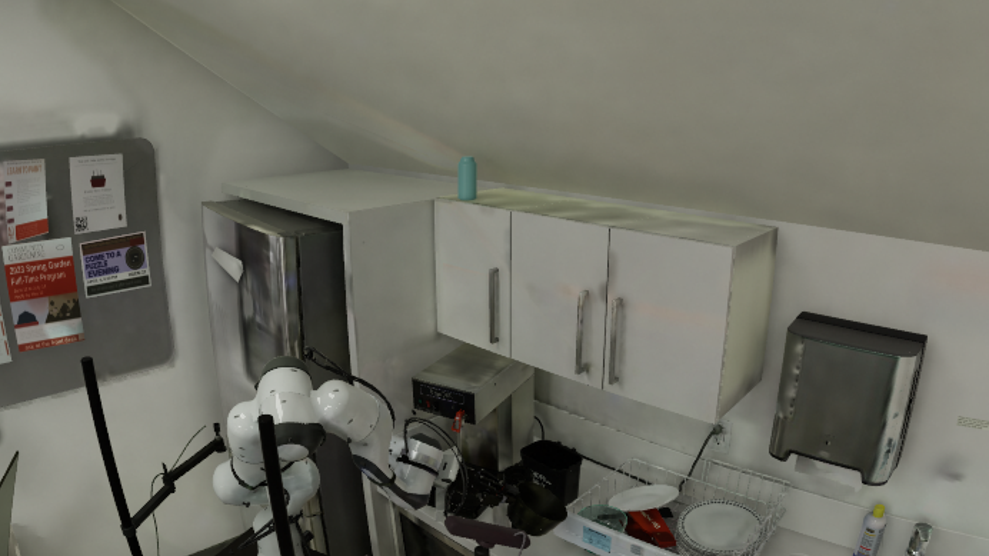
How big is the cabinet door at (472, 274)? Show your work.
Actual span ≈ 45.5 cm
Opposite edges: (471, 344), (474, 204)
Apparent span = √((474 − 471)² + (344 − 204)²) = 140 px
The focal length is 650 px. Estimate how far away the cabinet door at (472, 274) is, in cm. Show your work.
Distance = focal length × actual span / apparent span = 650 × 45.5 / 140 = 211.2 cm
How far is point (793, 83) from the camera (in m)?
1.093
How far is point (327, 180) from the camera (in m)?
2.485
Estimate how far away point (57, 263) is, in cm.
185.1
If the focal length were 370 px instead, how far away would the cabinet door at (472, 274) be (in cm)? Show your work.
Distance = focal length × actual span / apparent span = 370 × 45.5 / 140 = 120.2 cm
